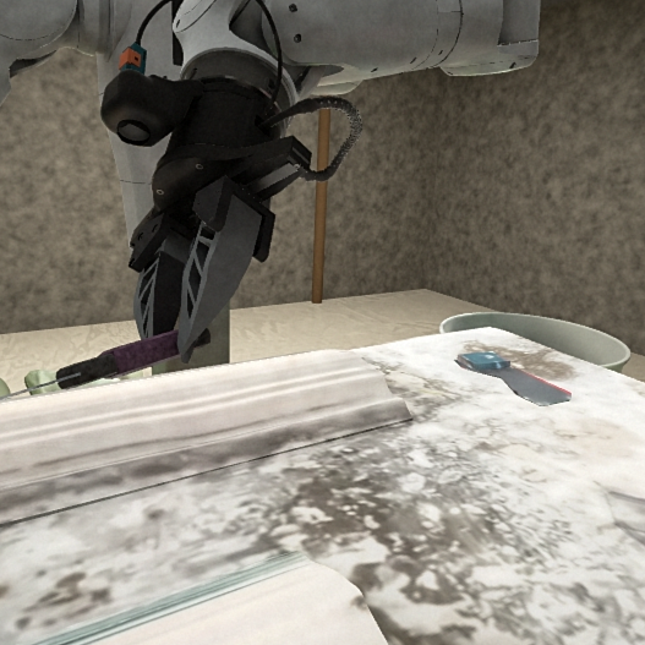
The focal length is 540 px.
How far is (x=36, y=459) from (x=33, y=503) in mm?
32

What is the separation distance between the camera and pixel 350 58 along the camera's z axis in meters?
0.399

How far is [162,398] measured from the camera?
39.7cm

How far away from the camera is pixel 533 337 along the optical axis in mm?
1750

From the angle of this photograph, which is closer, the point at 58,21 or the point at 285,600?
the point at 285,600

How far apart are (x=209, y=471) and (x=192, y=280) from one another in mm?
142

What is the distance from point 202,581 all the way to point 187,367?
1.762ft

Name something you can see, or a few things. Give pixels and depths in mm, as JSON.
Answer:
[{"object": "black putty knife", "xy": [151, 351], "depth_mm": 257}, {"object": "grey scraper", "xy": [547, 391], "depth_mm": 511}, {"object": "small blue block", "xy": [482, 362], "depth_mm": 554}, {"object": "long white molding", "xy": [179, 441], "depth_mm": 368}]

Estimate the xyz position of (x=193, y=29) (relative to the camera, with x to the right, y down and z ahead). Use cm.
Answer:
(-8.7, -19.7, 35.2)

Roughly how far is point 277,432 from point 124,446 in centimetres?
10.4

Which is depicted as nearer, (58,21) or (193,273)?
(193,273)

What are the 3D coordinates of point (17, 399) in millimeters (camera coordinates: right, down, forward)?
(-239, 60, 414)

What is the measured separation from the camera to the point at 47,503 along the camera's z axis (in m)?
0.308

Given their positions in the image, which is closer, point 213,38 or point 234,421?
point 213,38

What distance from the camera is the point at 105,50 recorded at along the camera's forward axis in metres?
0.637

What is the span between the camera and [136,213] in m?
0.698

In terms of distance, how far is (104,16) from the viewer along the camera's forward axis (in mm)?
594

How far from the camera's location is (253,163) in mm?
283
